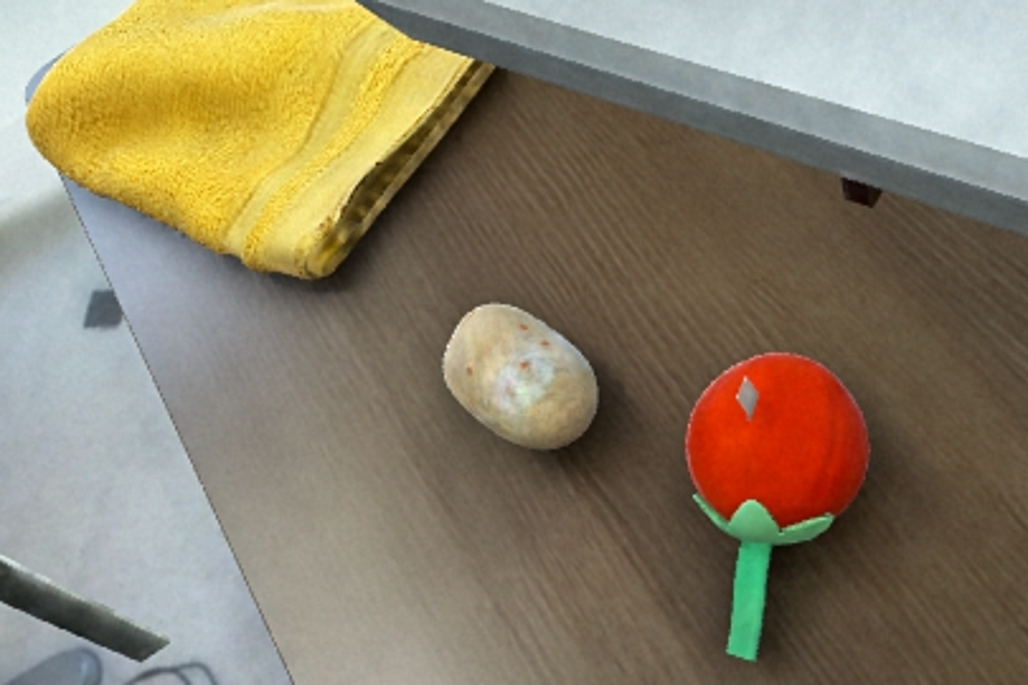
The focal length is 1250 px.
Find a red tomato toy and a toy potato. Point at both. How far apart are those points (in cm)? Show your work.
Red tomato toy: at (803, 422), depth ≈ 33.2 cm
Toy potato: at (511, 346), depth ≈ 38.2 cm
Gap across the image ≈ 8.4 cm
Depth gap = 38.2 − 33.2 = 5.0 cm
Straight-line distance = √(gap across the image² + depth gap²) = √(8.4² + 5.0²) = 9.8 cm
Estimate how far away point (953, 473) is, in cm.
36.2
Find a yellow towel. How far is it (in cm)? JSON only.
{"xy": [219, 156], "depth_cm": 49.1}
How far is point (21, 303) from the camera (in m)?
1.522
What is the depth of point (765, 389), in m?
0.336
